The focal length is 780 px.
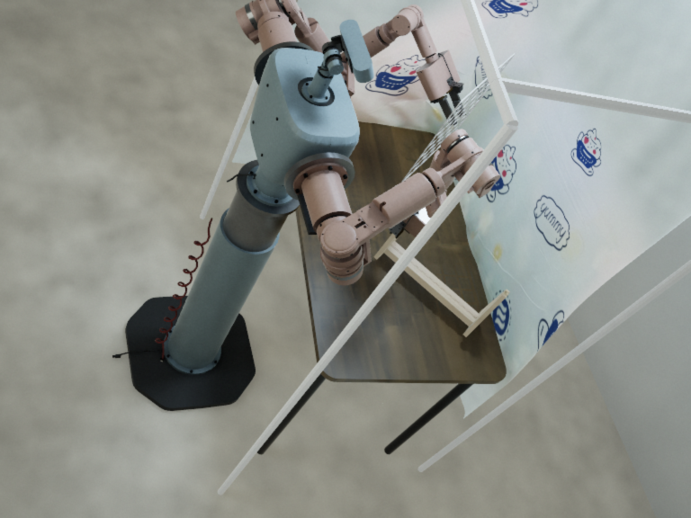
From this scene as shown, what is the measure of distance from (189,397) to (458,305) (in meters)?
1.019

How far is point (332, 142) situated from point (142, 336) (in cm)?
135.5

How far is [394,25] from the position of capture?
2160mm

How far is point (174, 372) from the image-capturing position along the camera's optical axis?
108.21 inches

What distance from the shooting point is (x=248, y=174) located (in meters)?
2.044

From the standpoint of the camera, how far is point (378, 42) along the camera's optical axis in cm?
223.7

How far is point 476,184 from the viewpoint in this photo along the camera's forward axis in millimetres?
1692

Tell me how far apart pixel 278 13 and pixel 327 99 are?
357 millimetres

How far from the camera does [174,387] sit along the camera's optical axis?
2719 mm

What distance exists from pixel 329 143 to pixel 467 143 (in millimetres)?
307

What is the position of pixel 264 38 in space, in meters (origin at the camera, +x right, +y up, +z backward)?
(-0.209, 0.566, -1.986)

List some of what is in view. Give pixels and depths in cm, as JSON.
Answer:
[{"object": "light wooden stand", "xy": [419, 273], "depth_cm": 237.4}]

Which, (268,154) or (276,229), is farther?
(276,229)

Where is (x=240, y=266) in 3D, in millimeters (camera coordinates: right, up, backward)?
(-303, -22, -2243)

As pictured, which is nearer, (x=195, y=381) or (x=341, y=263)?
(x=341, y=263)

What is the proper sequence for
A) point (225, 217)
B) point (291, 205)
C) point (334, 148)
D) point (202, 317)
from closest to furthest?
point (334, 148)
point (291, 205)
point (225, 217)
point (202, 317)

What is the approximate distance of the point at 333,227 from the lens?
1.652m

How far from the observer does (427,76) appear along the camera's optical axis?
2221 millimetres
